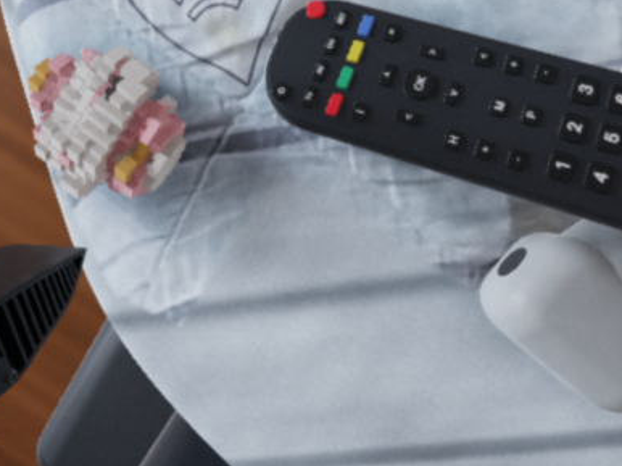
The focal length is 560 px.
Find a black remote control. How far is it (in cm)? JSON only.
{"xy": [418, 116], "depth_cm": 16.8}
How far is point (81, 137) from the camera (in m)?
0.19
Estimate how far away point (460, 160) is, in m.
0.16
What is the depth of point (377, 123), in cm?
17.0
